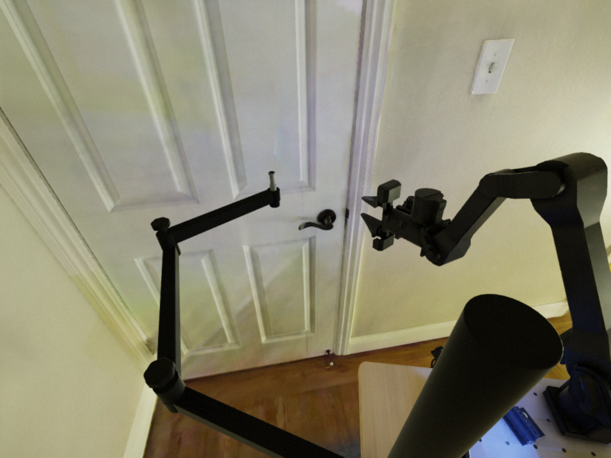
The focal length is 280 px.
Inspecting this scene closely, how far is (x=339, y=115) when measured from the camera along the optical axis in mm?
738

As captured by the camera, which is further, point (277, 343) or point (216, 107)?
point (277, 343)

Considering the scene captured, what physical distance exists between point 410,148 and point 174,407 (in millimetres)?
823

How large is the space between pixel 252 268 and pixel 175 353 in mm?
701

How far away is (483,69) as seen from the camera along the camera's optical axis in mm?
728

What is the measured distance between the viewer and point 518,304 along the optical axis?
0.333 feet

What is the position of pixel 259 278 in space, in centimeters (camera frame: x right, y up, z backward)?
(-17.2, -18.6, -104.6)

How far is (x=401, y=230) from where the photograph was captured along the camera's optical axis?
64.7 cm

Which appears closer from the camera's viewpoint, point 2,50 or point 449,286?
point 2,50

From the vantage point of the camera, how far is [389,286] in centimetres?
120.6

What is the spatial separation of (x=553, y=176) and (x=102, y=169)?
91.4cm

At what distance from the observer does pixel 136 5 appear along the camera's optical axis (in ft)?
1.802

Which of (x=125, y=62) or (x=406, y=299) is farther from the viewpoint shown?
(x=406, y=299)

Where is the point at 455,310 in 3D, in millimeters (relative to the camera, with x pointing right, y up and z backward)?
(767, -416, -1417)

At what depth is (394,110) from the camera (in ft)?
2.476

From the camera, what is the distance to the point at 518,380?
8.8 cm

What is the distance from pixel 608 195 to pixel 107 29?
5.646ft

